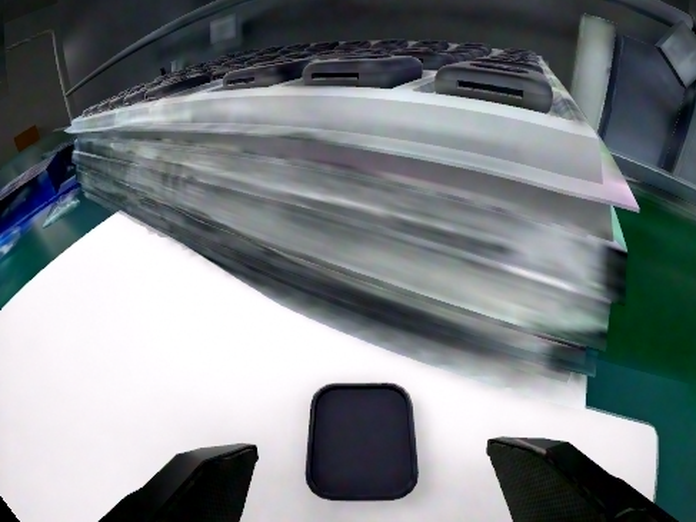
1. how far ahead of the gripper tips is the tray at (392,248) along its axis
About 21 millimetres.
2. left or right for point (326,166)
Left.
3. How far to the left or right of where the gripper is pointing is the watch case at (385,461)?
For the watch case at (385,461): 4 millimetres to the right.
4. move needed by the fingertips to reach point (516,286), gripper frame
It's 43 millimetres to the right, 50 millimetres up and 7 millimetres forward.
5. Which way, and how far, should the hand shift sideways to be centered on the tray at (392,248)?
For the tray at (392,248): 6 millimetres to the right.
